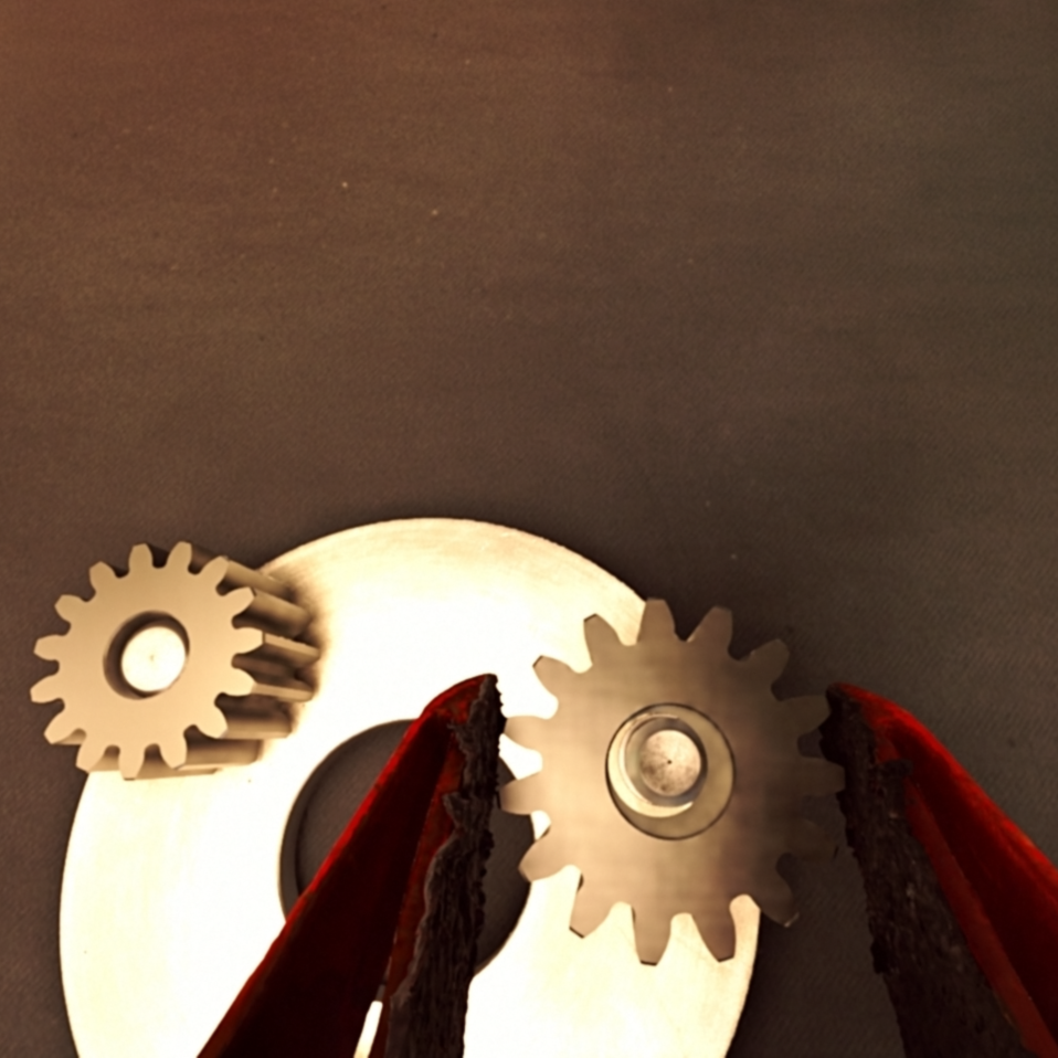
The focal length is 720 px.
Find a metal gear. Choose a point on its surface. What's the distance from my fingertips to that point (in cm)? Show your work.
Where the fingertips would meet: pixel (663, 721), depth ≈ 10.1 cm
Metal gear: pixel (231, 717), depth ≈ 12.7 cm
Forward = object depth - fingertip depth = 12.7 - 10.1 = 2.6 cm
Right of the fingertips ≈ -7.3 cm
Down from the fingertips ≈ 0.6 cm
Straight-line distance = √(forward² + right² + down²) = √(2.6² + (-7.3)² + 0.6²) = 7.8 cm
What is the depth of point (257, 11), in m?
0.219
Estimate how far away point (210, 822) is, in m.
0.145
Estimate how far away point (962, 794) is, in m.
0.077
